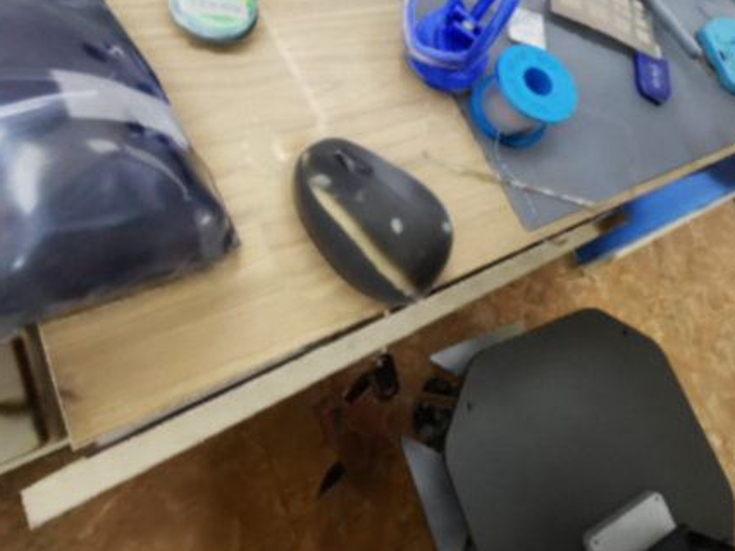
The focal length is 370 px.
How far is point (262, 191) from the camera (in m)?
0.20
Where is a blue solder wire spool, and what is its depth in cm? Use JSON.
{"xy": [541, 100], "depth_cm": 22.0}
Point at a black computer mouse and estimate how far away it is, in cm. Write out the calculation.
Position in the image: (396, 255)
Opposite edges: (292, 171), (443, 271)
Size in the image = √((443 - 292)² + (271 - 171)²) = 181 px
Actual size ≈ 8.9 cm
Depth = focal length × actual size / size in the image = 370 × 8.9 / 181 = 18.2 cm
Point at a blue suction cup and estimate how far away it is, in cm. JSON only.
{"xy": [448, 31], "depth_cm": 22.1}
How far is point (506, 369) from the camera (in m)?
0.64
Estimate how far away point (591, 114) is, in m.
0.27
